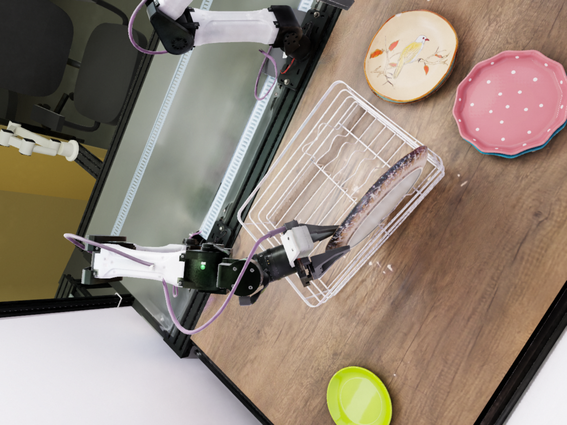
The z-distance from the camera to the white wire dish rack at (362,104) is 958 mm.
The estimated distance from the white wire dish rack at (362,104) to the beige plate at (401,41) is 164 mm.
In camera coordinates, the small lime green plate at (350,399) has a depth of 965 mm.
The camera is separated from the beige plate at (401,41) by 956 mm.
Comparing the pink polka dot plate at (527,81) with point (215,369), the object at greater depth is point (215,369).
